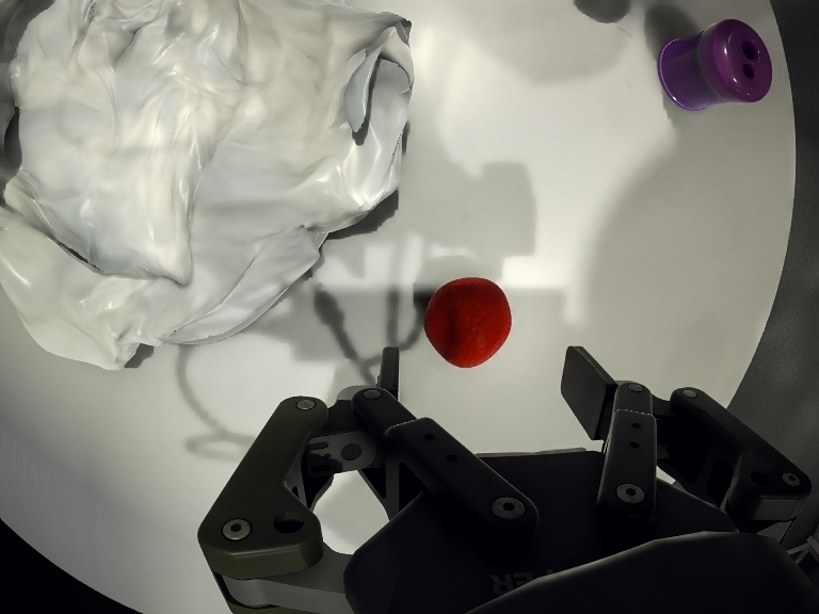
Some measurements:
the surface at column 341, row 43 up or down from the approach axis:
up
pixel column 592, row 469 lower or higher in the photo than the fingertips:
lower
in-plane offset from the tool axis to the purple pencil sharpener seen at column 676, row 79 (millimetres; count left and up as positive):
-121, 140
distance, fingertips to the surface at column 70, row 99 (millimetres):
295
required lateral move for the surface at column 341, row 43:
left
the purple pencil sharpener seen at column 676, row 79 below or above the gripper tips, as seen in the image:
above
